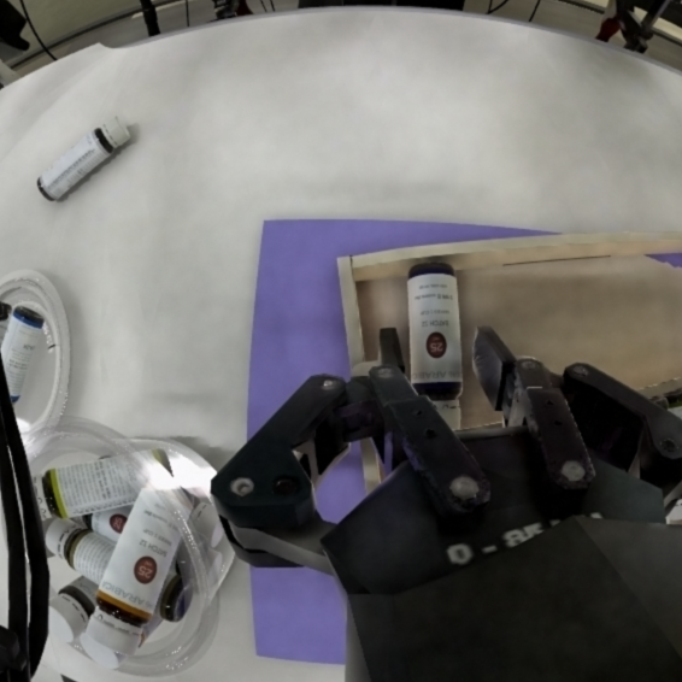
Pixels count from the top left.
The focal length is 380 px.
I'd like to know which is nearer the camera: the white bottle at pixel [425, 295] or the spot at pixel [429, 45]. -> the white bottle at pixel [425, 295]
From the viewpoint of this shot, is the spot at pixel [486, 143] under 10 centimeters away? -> no
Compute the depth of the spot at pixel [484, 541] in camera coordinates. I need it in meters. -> 0.064 meters
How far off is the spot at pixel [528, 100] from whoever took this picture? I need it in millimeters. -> 217 millimeters
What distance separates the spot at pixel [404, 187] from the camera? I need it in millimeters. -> 210 millimeters
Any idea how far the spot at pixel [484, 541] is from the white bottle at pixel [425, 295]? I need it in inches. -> 4.9 inches
